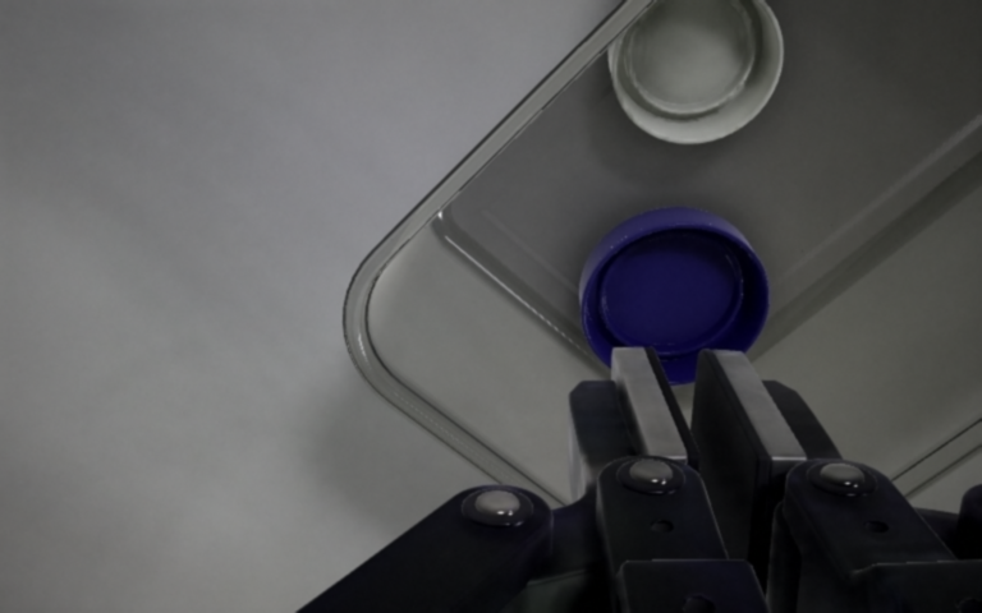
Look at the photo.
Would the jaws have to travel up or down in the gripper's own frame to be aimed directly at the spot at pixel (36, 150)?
up
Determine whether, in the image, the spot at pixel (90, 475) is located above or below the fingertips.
below
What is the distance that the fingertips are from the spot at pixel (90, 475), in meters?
0.167 m
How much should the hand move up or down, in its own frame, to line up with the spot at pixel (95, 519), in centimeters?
down: 7.5 cm
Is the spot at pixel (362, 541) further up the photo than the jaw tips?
no
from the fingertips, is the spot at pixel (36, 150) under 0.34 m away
yes
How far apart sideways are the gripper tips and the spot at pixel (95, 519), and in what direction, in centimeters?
left: 12.9 cm
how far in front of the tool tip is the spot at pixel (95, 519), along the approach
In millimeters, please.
92 mm
